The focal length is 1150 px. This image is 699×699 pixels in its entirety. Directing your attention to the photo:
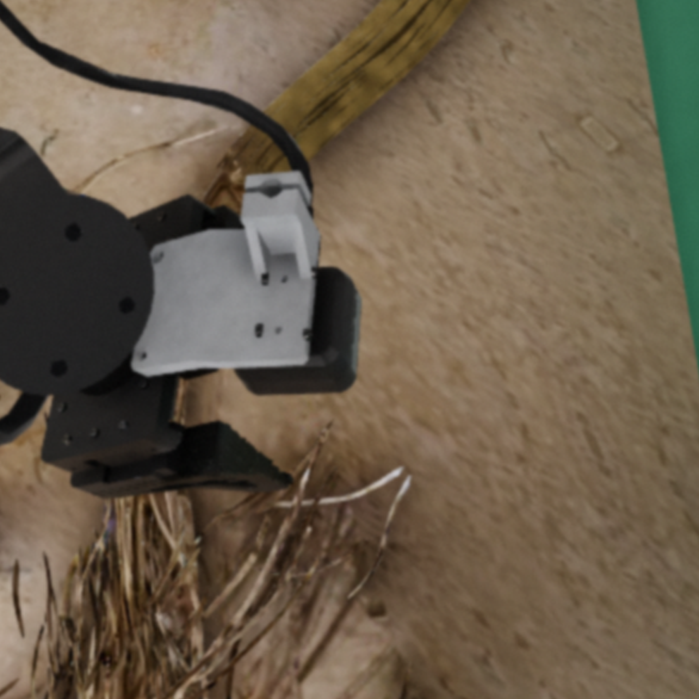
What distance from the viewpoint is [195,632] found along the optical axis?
53.0cm

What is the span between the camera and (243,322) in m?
0.393

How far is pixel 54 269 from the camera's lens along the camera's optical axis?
311 mm

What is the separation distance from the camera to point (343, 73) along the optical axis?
662 millimetres

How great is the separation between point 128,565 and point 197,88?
0.222 m

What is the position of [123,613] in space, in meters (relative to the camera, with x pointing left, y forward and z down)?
(0.105, 0.539, 0.122)

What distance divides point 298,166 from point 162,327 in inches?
3.22

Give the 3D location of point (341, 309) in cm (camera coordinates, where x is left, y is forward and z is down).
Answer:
(0.3, 39.7, -1.4)

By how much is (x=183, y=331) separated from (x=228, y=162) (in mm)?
257

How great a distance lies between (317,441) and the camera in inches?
23.32

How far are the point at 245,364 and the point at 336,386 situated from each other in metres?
0.034

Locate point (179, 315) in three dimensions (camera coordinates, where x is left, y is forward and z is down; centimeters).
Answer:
(6.0, 40.5, -1.2)

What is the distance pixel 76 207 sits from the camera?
0.311 metres

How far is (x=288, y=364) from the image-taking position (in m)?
0.386

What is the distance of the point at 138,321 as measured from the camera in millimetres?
333

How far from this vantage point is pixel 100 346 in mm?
327
